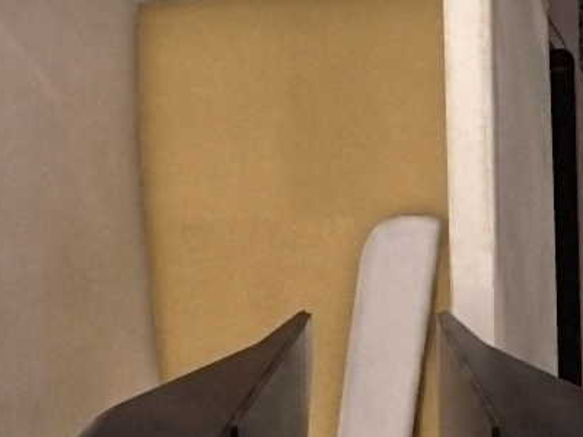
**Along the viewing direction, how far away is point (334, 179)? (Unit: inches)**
12.8 in or so.

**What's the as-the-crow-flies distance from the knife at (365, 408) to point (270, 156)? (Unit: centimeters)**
They're about 10.3 cm apart.

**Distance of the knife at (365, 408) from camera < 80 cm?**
yes

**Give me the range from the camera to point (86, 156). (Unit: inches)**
It's roughly 12.8 in from the lens.

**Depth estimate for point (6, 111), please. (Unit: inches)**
Looks like 11.3 in.

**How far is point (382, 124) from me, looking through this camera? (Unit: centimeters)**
About 31.6 cm from the camera.

